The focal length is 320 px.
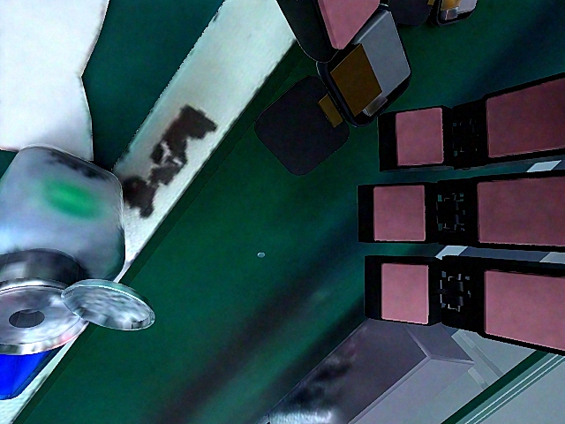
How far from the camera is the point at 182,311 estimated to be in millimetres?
283

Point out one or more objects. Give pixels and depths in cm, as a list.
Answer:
- white bottle [50, 215]: 12.5 cm

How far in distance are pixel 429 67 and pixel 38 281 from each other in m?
0.267

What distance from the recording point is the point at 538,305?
106 millimetres

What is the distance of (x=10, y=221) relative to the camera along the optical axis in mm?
115

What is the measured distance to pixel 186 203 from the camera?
220 millimetres

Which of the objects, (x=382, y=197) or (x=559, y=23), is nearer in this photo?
(x=382, y=197)

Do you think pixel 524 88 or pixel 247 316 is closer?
pixel 524 88

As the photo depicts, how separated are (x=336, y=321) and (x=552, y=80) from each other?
36.5cm

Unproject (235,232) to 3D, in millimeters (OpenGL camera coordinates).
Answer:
(-38, -17, -254)

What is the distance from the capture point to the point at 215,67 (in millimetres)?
176

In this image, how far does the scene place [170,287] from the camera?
26.0cm

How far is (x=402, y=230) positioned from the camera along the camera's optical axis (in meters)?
0.133

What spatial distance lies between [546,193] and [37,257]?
18.0cm

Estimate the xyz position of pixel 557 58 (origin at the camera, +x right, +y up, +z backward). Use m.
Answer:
(0.253, 0.141, -0.291)

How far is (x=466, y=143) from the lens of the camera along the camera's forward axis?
138 millimetres

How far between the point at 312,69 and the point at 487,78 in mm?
171

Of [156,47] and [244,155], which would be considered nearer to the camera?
[156,47]
